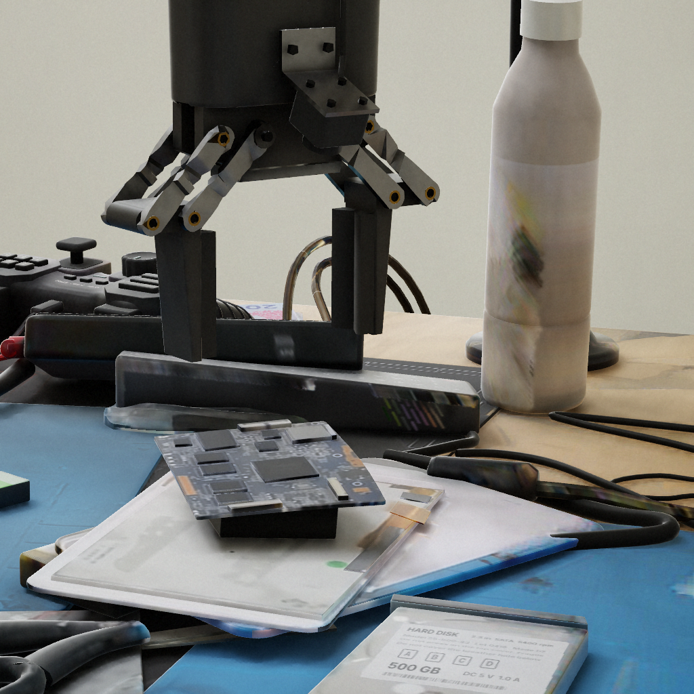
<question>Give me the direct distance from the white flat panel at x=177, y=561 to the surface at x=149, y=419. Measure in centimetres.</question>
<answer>approximately 25.9 centimetres</answer>
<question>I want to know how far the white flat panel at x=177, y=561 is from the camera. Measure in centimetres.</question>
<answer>approximately 84.1 centimetres</answer>
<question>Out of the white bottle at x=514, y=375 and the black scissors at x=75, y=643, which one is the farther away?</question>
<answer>the white bottle</answer>
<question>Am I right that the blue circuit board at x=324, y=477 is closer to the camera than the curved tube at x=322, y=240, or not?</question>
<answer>yes</answer>
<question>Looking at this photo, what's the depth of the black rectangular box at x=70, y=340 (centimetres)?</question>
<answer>approximately 112.9 centimetres</answer>
